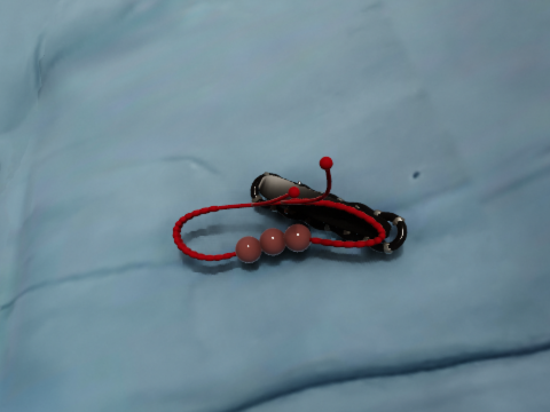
does the camera sit more than 0.43 m from the spot at pixel <387, 95>
Answer in JSON. Answer: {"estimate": false}
camera to the red beaded cord located at <250, 245> distance pls
In m, please. Answer in JSON. Answer: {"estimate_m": 0.159}
Where along the depth axis is the spot at pixel <284, 10>, counting from the camera (m)? Answer in JSON. Answer: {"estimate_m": 0.192}
In this picture, how far from the camera is the spot at pixel <199, 116> (m)? Answer in JSON. Answer: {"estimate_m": 0.190}
